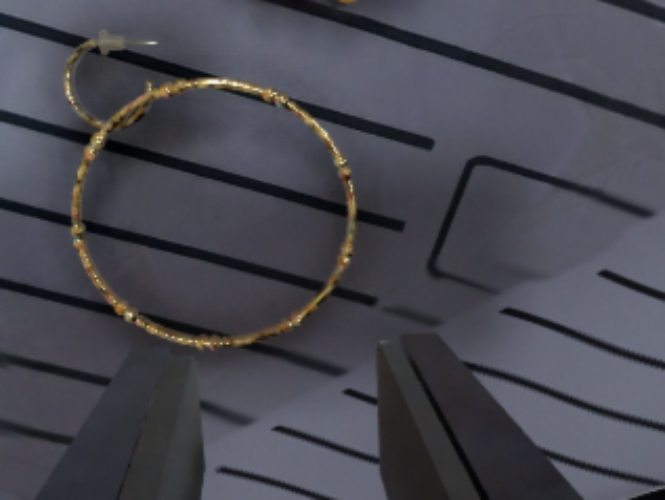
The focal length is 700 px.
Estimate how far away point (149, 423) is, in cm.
6.1
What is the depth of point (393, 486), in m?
0.07
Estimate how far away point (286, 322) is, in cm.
16.2
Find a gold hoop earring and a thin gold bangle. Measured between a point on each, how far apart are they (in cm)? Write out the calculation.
Gold hoop earring: at (80, 110), depth: about 14.2 cm
Thin gold bangle: at (93, 150), depth: about 14.1 cm
Difference in the image plane: about 0.9 cm
Depth difference = 14.2 - 14.1 = 0.1 cm
Distance = sqrt(difference in the image plane^2 + depth difference^2) = sqrt(0.9^2 + 0.1^2) = 0.9 cm
